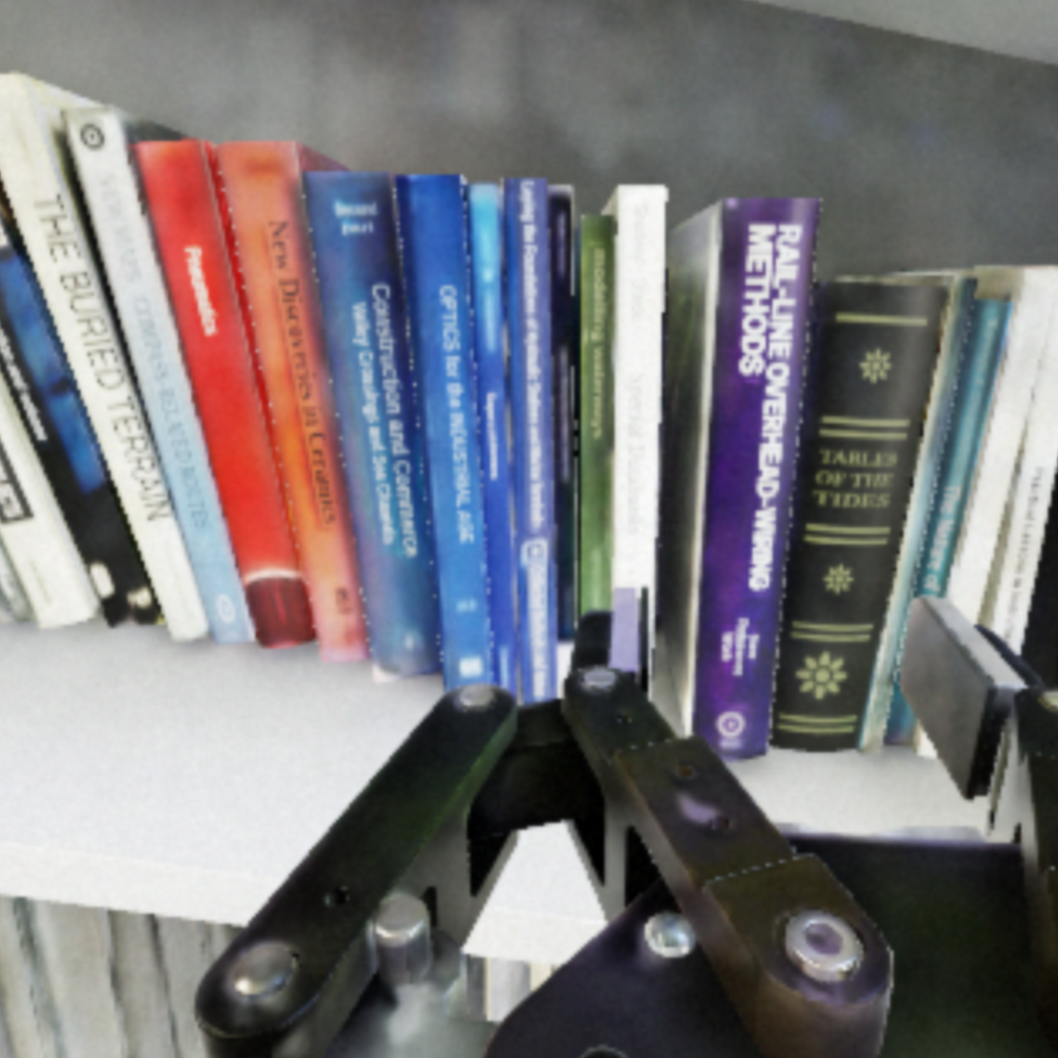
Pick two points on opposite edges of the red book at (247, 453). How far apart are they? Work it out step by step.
True size ≈ 22.5 cm
Edges: (170, 141), (295, 644)
Size in pixels = sqrt((295 - 170)^2 + (644 - 141)^2) = 518 px
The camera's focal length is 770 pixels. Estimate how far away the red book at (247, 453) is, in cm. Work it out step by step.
Depth = focal length * true size / size in pixels = 770 * 22.5 / 518 = 33.4 cm
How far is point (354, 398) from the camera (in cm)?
33.4
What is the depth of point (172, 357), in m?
0.336
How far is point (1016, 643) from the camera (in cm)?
38.1
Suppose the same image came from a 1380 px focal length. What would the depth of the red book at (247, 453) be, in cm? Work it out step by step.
Depth = focal length * true size / size in pixels = 1380 * 22.5 / 518 = 59.9 cm
